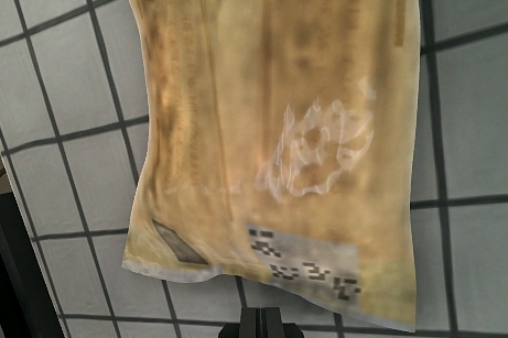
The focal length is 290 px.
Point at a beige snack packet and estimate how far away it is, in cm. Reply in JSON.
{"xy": [257, 118], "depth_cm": 7.1}
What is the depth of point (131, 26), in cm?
11.2
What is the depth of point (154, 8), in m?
0.08
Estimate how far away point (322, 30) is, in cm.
6.4
